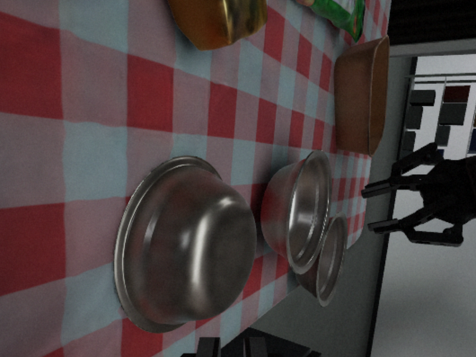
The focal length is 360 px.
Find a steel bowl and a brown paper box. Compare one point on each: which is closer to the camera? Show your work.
Steel bowl: at (157, 257), depth ≈ 21.8 cm
Brown paper box: at (354, 67), depth ≈ 49.0 cm
Compare the depths: 21.8 < 49.0
Answer: steel bowl
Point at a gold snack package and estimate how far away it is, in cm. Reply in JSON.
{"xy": [221, 3], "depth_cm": 20.0}
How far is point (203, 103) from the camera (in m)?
0.269
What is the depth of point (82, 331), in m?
0.207
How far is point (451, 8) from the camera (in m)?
0.736
